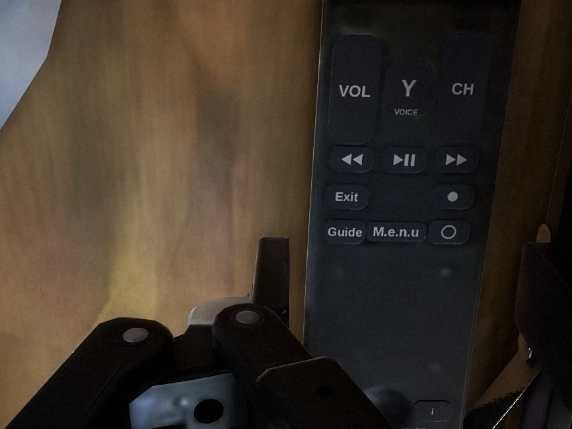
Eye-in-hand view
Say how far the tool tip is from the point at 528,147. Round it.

Estimated at 2 in.

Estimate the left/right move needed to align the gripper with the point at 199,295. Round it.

2 in left to line up with the point at 199,295.

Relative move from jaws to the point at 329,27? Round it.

Move the gripper 1 in left, 2 in up and 0 in forward.

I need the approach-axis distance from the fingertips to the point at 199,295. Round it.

That'd be 1 in.

